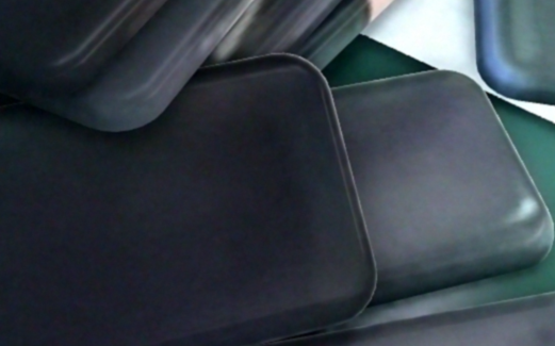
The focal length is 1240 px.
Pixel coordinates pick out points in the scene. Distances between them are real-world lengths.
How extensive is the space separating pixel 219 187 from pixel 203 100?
17 mm

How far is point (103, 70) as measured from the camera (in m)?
0.23

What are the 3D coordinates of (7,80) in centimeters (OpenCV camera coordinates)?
(-4.8, -1.7, 22.6)

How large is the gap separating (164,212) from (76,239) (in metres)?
0.02

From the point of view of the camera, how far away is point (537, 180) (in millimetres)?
282

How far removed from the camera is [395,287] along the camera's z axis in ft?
0.84

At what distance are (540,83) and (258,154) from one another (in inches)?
3.41

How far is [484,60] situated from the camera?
29.4 centimetres

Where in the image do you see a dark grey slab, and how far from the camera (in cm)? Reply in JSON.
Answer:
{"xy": [188, 22], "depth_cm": 24.2}

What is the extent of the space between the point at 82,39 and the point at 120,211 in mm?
32

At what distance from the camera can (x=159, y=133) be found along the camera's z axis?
236 millimetres

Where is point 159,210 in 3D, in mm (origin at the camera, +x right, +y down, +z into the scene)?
(-22, 7, 233)

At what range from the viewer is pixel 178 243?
23.2cm

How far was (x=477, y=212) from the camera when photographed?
26.6cm

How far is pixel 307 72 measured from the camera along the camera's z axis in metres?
0.24
